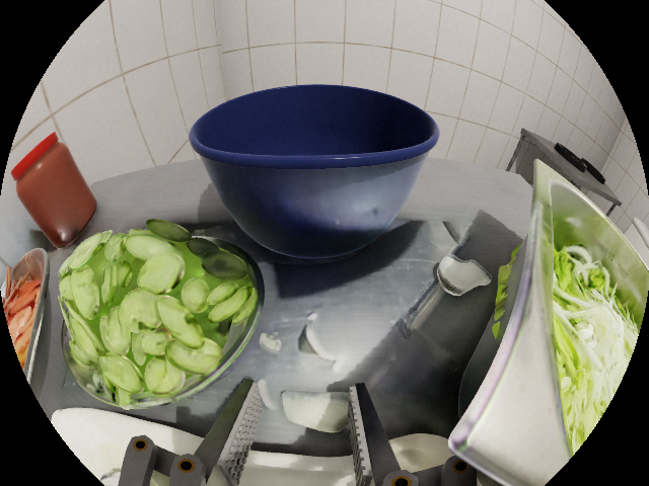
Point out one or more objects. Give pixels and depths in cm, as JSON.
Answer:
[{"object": "cucumber slice", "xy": [88, 295], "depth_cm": 7.1}, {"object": "rectangular steel tray", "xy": [508, 378], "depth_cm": 3.6}, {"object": "dark blue round container", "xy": [317, 188], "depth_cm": 10.7}, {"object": "reddish-brown jar", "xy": [78, 204], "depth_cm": 18.4}]

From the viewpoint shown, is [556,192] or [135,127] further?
[135,127]

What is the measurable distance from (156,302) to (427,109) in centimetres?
149.4

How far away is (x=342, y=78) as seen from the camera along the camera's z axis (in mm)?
1003

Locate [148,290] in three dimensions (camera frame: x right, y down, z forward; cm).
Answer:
(-9.4, 2.5, 9.3)

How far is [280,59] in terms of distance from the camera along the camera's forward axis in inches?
35.83

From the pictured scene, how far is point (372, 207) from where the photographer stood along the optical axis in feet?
0.418

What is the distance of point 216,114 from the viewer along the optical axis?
165mm

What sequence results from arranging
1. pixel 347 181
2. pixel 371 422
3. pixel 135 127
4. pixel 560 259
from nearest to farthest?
1. pixel 371 422
2. pixel 347 181
3. pixel 560 259
4. pixel 135 127

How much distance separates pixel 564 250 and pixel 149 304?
35.7 cm

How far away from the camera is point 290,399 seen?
0.105 meters

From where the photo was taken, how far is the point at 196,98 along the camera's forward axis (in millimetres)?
715

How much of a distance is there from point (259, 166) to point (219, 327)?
96 millimetres

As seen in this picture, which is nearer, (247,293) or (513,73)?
(247,293)

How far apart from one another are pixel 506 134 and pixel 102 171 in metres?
2.090

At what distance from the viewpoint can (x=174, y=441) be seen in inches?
2.93

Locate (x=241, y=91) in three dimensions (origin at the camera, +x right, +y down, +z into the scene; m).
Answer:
(-0.478, -0.876, 1.041)

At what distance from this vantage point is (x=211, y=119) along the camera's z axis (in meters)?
0.160
